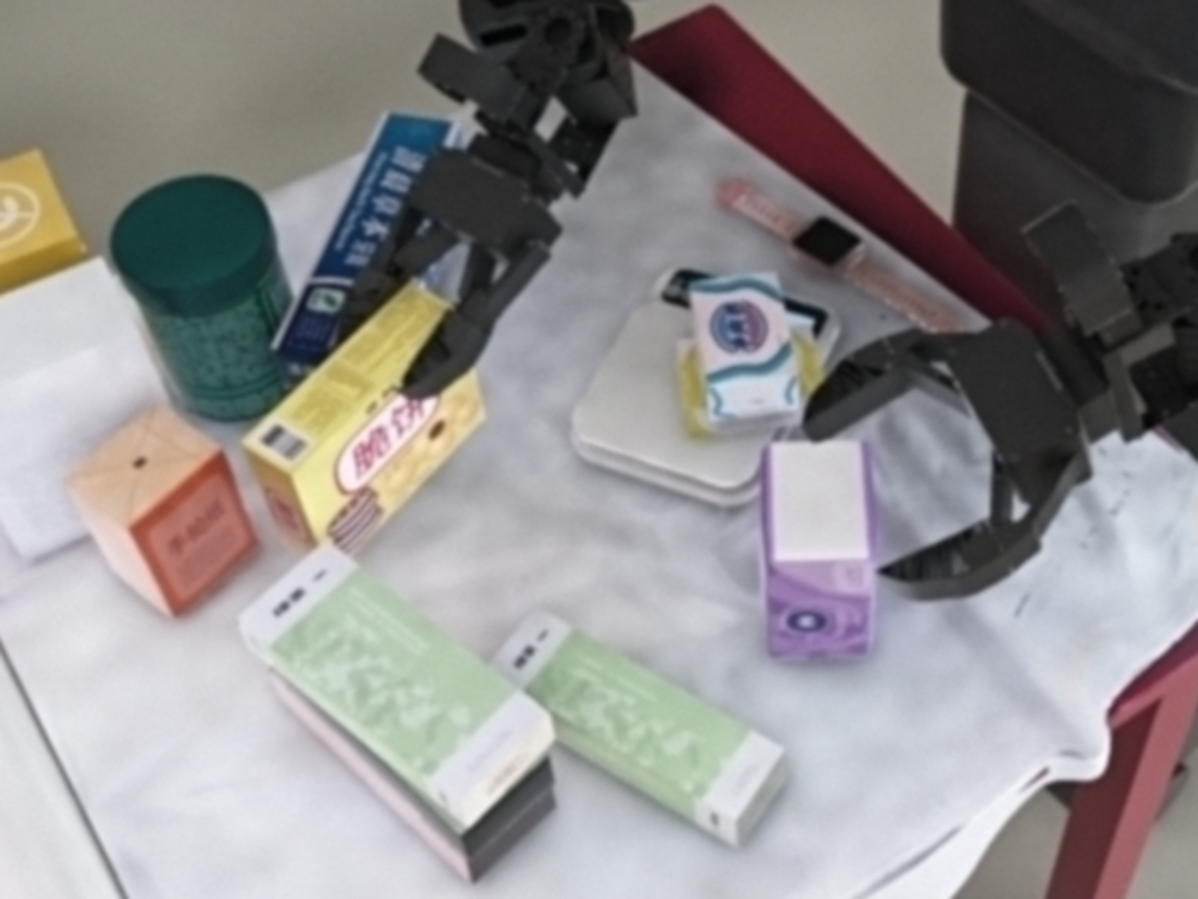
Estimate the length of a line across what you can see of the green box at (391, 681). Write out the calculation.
Actual span ≈ 7.6 cm
Edge pixels: (351, 731), (438, 626)
Apparent span = √((438 − 351)² + (731 − 626)²) = 136 px
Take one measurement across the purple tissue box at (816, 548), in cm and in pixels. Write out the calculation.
Actual span ≈ 7.1 cm
Edge pixels: (759, 548), (878, 548)
Apparent span = 878 − 759 = 119 px
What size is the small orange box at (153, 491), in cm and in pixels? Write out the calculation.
Actual span ≈ 12.2 cm
Edge pixels: (111, 438), (223, 579)
Apparent span = √((223 − 111)² + (579 − 438)²) = 180 px
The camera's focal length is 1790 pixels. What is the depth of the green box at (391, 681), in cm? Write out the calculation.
Distance = focal length × actual span / apparent span = 1790 × 7.6 / 136 = 100.0 cm
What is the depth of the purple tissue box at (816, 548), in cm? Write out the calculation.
Distance = focal length × actual span / apparent span = 1790 × 7.1 / 119 = 106.8 cm
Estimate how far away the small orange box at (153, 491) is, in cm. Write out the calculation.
Distance = focal length × actual span / apparent span = 1790 × 12.2 / 180 = 121.3 cm
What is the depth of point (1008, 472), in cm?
90.4
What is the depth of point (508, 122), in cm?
110.3
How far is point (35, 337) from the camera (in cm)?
110.6
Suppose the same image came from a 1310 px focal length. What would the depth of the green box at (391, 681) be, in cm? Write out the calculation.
Distance = focal length × actual span / apparent span = 1310 × 7.6 / 136 = 73.2 cm
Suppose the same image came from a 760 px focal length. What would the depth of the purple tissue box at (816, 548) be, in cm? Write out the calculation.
Distance = focal length × actual span / apparent span = 760 × 7.1 / 119 = 45.3 cm
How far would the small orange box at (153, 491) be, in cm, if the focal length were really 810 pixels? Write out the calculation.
Distance = focal length × actual span / apparent span = 810 × 12.2 / 180 = 54.9 cm
